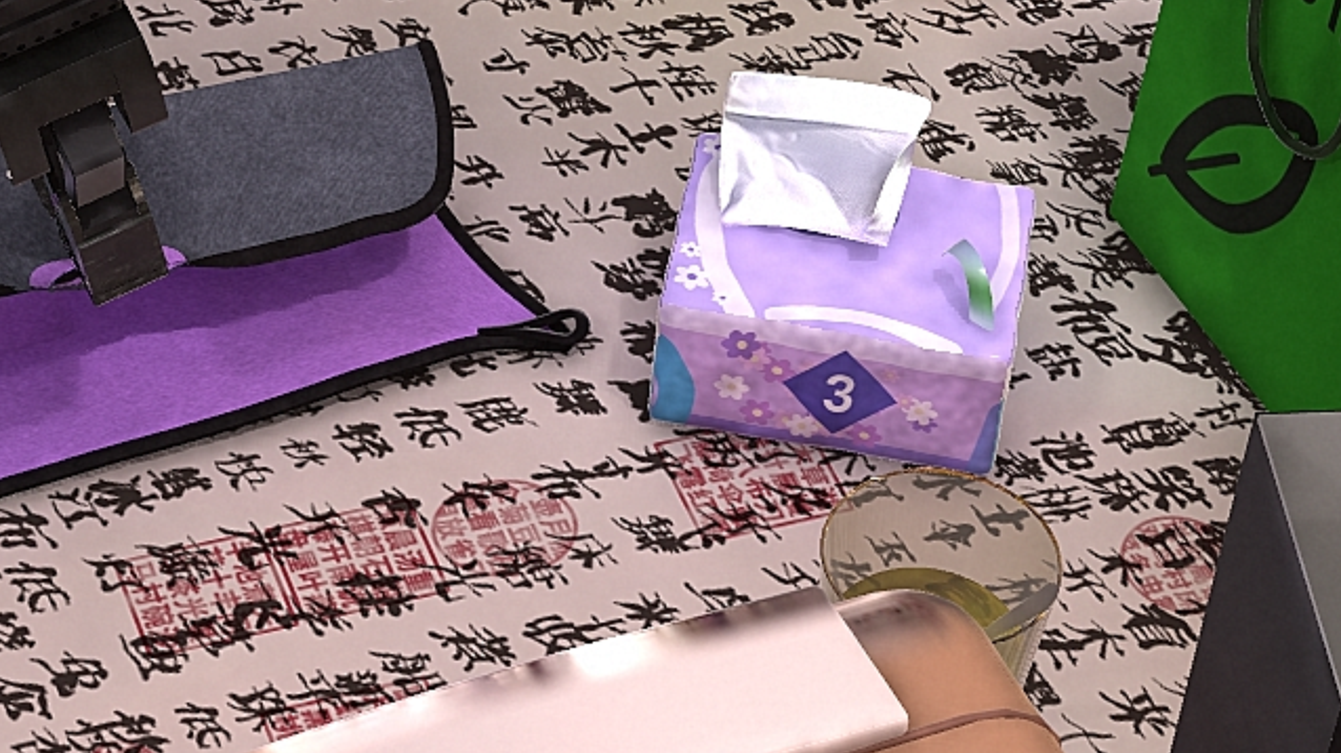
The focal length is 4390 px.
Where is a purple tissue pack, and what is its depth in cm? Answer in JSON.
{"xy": [852, 270], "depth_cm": 157.7}
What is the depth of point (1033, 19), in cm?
177.7
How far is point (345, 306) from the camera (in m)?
1.611
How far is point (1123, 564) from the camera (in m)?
1.563
